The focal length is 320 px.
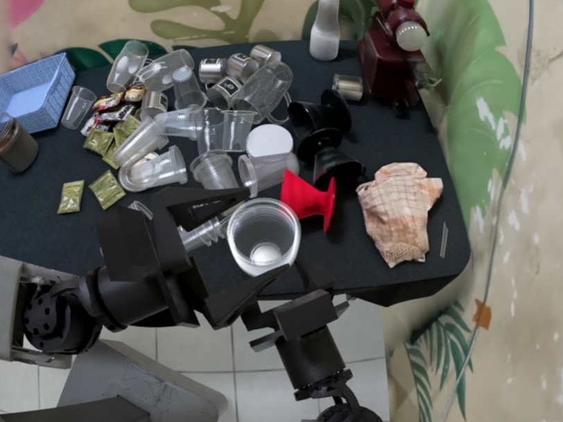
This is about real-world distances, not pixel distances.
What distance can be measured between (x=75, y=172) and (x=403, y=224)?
2.029 feet

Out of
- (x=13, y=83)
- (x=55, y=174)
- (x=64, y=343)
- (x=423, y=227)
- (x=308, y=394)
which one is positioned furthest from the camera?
(x=13, y=83)

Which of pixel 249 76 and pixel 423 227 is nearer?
pixel 423 227

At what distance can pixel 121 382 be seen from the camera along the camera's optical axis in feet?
2.606

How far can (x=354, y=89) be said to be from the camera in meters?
0.596

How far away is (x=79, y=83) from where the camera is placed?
0.677 meters

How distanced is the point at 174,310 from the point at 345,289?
31.1cm

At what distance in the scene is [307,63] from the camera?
0.684m

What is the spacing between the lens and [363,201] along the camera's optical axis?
1.632ft

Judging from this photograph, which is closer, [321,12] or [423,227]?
[423,227]

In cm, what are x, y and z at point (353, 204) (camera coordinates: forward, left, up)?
(53.4, -12.1, 1.1)

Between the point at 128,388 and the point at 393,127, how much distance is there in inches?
38.96

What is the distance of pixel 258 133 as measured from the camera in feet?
1.897

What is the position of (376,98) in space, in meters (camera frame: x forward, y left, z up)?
(0.609, -0.193, 0.227)

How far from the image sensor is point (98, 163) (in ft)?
1.864

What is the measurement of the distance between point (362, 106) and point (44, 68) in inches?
32.08

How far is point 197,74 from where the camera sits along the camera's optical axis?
2.193ft

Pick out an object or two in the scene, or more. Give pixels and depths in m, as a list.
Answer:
- red coffee dripper (308,206): 0.467 m
- black coffee dripper (339,167): 0.538 m
- clear cup (209,121): 0.541 m
- checked cloth (388,228): 0.464 m
- maroon coffee grinder (400,23): 0.480 m
